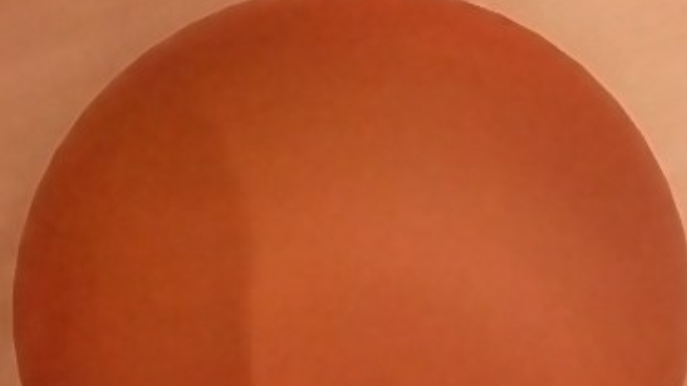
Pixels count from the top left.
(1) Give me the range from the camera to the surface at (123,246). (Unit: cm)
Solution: 9.5
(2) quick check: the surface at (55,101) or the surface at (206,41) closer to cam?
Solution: surface at (206,41)
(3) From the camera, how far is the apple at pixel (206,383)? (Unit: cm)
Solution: 9.4
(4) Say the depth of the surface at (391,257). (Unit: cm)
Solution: 9.1
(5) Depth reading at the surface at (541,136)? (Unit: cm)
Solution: 9.7
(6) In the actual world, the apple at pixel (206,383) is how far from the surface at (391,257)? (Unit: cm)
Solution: 1.9
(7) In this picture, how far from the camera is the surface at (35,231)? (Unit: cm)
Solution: 10.6
